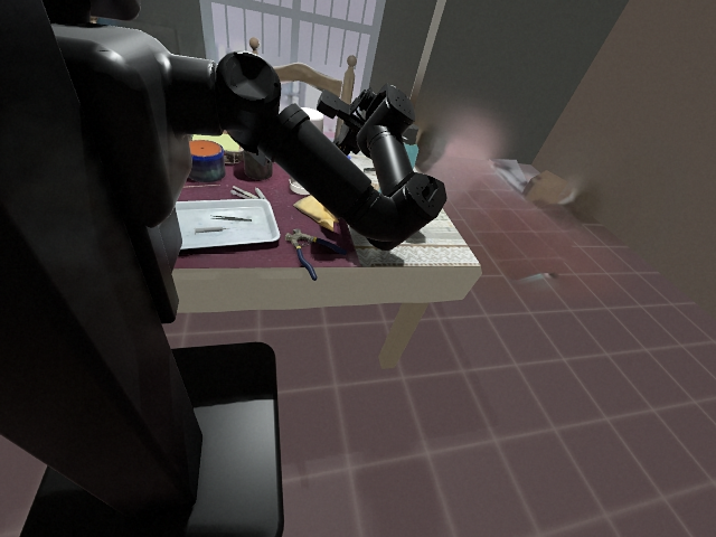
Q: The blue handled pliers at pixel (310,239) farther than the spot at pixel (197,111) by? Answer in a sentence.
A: It's 514mm farther away.
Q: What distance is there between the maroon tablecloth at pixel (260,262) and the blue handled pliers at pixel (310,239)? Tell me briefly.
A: Roughly 166mm in a straight line.
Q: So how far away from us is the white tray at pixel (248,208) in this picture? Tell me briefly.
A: 1011mm, roughly.
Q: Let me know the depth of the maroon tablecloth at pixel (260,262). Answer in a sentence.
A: Its depth is about 860mm.
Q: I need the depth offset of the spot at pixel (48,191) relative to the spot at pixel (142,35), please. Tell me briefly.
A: -154mm, approximately.
